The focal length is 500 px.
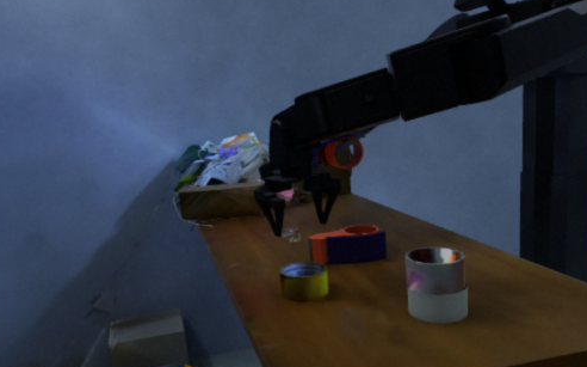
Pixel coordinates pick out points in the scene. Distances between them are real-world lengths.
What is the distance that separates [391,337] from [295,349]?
0.141 m

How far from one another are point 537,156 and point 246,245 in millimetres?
726

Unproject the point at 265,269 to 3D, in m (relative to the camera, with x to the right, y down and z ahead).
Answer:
(-0.063, 0.186, 1.071)

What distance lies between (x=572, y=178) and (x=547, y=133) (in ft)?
0.447

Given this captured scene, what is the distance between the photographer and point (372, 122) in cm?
80.6

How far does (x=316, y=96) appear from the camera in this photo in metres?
0.825

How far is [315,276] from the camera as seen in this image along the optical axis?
88.7 centimetres

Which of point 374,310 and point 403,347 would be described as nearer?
point 403,347

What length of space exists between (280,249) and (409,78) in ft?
1.862

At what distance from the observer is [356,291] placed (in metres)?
0.925

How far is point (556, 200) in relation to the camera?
1259 mm

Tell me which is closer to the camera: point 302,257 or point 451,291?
point 451,291

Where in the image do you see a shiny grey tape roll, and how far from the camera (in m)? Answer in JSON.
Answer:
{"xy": [424, 268], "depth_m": 0.775}

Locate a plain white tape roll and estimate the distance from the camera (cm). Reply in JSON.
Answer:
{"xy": [445, 312], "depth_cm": 78.0}

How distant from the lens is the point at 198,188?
1601 millimetres

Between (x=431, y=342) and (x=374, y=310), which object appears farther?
(x=374, y=310)

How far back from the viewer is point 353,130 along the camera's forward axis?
32.73 inches

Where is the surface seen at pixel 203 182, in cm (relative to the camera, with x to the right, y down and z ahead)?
(-32.0, -0.2, 173.6)

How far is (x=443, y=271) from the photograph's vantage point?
769mm

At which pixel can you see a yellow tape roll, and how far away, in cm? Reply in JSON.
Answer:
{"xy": [302, 287], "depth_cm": 88.4}
